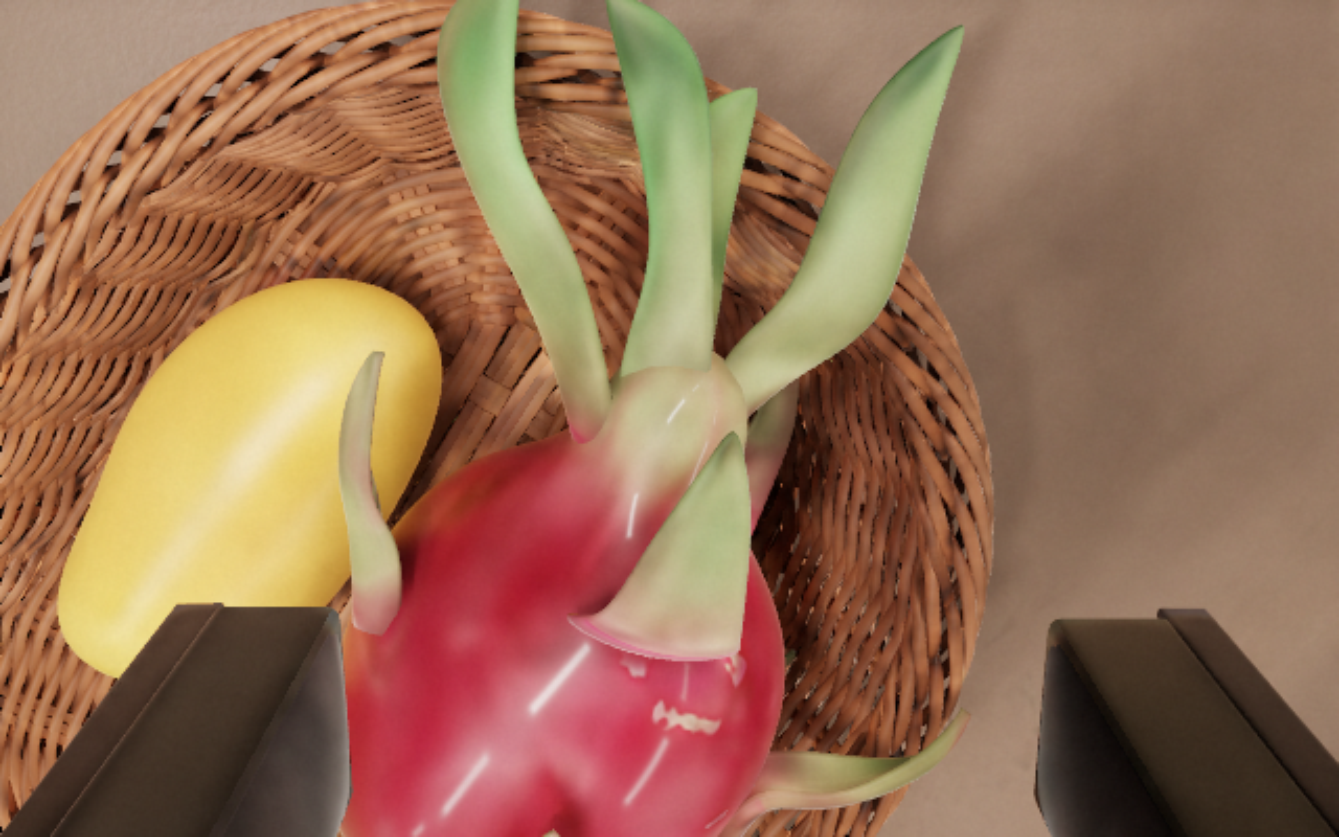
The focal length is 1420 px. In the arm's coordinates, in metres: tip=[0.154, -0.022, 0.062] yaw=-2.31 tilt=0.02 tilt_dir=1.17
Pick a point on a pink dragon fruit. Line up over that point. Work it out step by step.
Pink dragon fruit: pixel (624, 572)
Going straight down, the gripper lands at: (695, 338)
Gap right in the picture ≈ -0.013 m
Gap up in the picture ≈ -0.046 m
Picture right, in the arm's axes = (cos(yaw), sin(yaw)) = (cos(-2.31), sin(-2.31)) = (-0.674, -0.739)
Picture up, in the arm's axes = (-sin(yaw), cos(yaw)) = (0.739, -0.674)
Move = gap right · picture right + gap up · picture up = -0.013 · (-0.674, -0.739) + (-0.046) · (0.739, -0.674) = (-0.025, 0.041) m
Goal = tip + move = (0.154, -0.022) + (-0.025, 0.041) = (0.129, 0.019) m
Distance to move = √((-0.025)² + 0.041²) = 0.048 m
Lined up already (within 0.02 m)? 0.048 ≥ 0.02, so no
